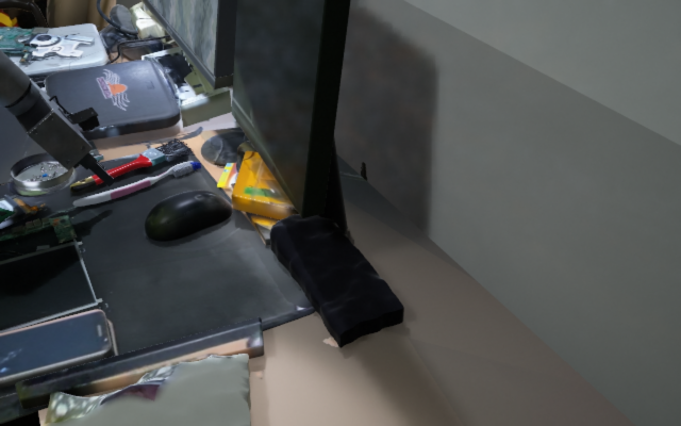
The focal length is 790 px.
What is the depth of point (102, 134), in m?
1.272
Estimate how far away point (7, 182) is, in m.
1.195
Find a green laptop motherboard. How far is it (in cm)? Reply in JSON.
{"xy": [15, 46], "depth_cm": 154.0}
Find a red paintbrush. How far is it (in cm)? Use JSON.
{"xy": [151, 158], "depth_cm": 121.1}
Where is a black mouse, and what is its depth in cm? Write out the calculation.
Position in the image: (171, 215)
Edges: (144, 227), (227, 200)
Span in pixels = √((227 - 144)² + (227 - 200)²) = 87 px
Actual span ≈ 11.9 cm
Depth = focal length · actual span / span in pixels = 790 · 11.9 / 87 = 108.1 cm
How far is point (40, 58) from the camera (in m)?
1.518
